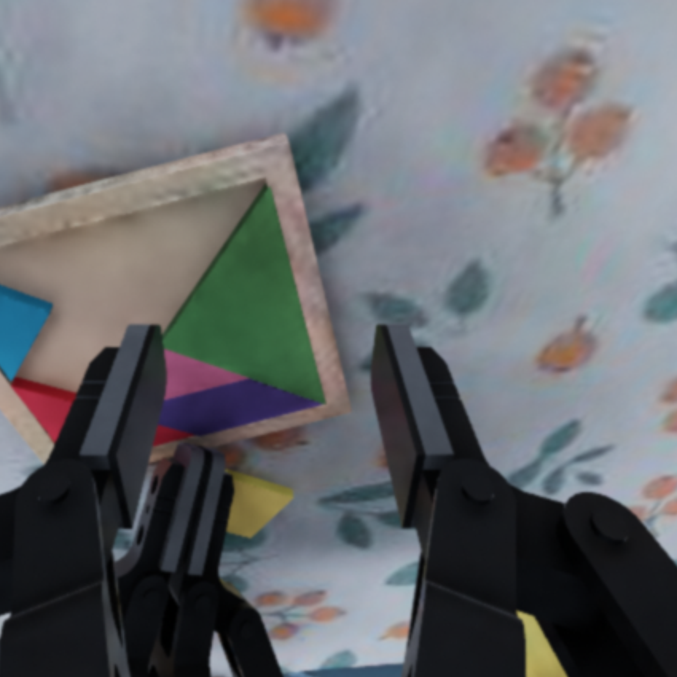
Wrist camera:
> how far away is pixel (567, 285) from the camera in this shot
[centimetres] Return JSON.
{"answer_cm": 20.8}
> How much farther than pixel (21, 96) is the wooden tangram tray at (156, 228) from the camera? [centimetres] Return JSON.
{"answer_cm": 3.4}
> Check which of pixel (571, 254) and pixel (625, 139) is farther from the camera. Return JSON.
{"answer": "pixel (571, 254)"}
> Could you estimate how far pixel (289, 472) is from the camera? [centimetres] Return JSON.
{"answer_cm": 25.5}
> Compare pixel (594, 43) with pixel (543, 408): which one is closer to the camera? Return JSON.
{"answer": "pixel (594, 43)"}
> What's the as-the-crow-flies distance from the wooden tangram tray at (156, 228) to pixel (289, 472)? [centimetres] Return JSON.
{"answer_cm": 13.9}
